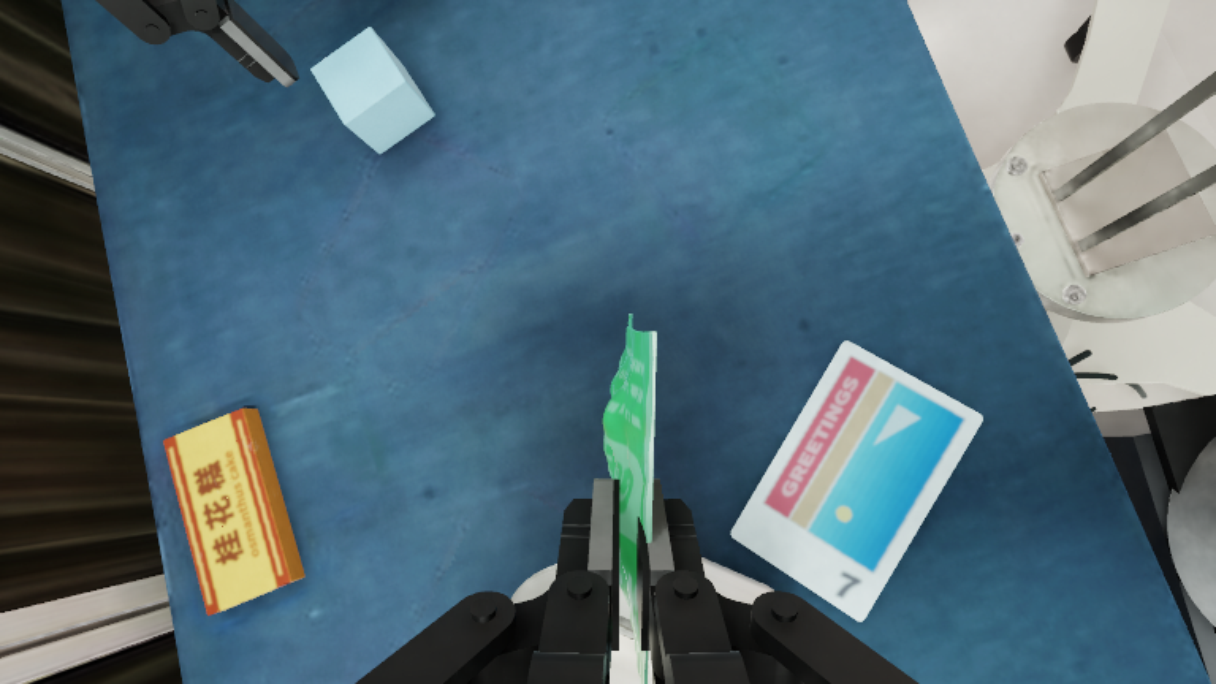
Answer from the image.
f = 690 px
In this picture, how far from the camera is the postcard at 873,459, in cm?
41.8 cm.
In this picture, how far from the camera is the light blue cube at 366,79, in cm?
45.5 cm.
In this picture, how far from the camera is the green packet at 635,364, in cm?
17.1 cm.
